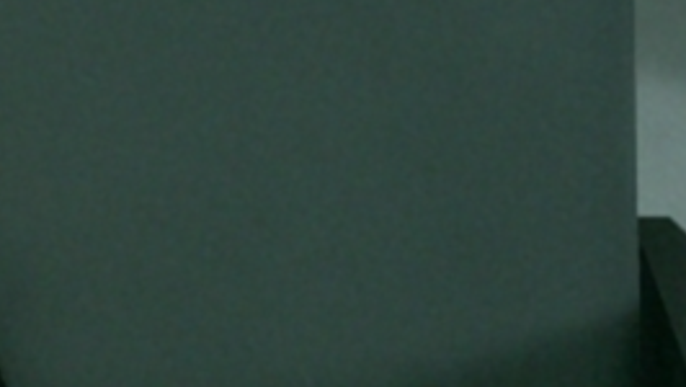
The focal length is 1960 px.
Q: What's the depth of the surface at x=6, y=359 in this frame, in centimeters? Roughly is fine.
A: Estimated at 7cm.
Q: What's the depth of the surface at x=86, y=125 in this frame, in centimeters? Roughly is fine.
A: Estimated at 7cm.
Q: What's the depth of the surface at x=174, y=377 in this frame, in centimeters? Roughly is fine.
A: Estimated at 7cm.
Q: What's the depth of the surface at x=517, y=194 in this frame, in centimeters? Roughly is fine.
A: Estimated at 7cm.
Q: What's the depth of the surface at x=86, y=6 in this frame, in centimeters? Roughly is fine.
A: Estimated at 7cm.
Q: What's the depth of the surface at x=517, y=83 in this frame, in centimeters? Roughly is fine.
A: Estimated at 7cm.
